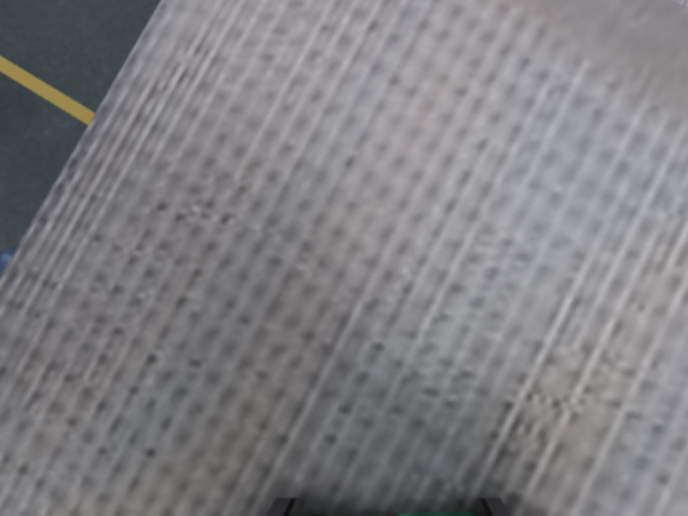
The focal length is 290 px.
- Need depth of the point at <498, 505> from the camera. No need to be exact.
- 7cm
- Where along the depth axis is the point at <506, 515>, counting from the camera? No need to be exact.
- 7cm
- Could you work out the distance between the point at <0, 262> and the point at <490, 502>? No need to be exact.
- 95cm
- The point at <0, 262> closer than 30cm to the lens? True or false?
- false
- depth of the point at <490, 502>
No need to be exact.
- 8cm
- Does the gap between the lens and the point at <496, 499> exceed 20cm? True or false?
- false
